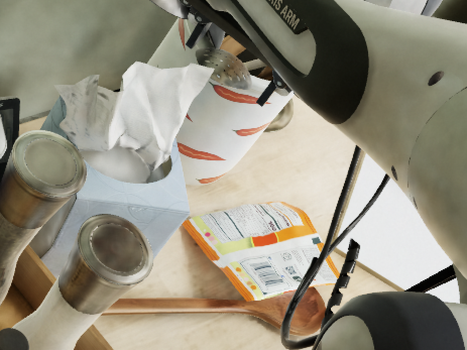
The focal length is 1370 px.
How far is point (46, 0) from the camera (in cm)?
121.4
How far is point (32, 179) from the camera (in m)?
1.071
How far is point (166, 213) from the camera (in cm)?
121.4
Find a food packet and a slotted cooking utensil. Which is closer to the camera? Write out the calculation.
Food packet: at (261, 236), depth ≈ 139.3 cm
Slotted cooking utensil: at (232, 72), depth ≈ 121.9 cm
Depths: 121.9 < 139.3
Answer: slotted cooking utensil
